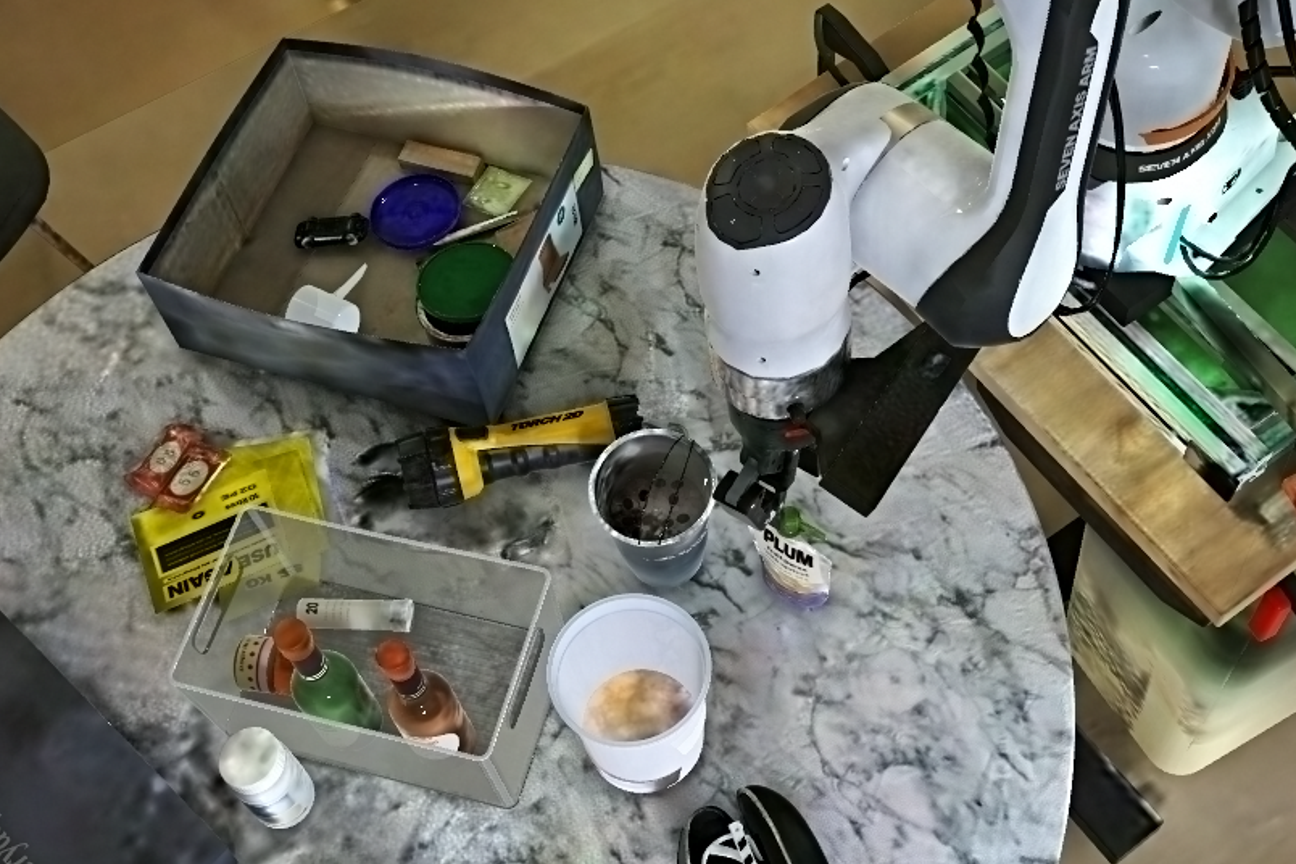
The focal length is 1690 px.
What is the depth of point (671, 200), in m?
1.547
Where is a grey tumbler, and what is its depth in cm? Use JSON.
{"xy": [685, 510], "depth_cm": 125.9}
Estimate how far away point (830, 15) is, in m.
1.498
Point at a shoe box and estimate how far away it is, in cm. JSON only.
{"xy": [340, 103], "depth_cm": 158.6}
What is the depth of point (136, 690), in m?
1.368
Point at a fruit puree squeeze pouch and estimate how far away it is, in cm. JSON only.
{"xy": [787, 560], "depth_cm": 128.6}
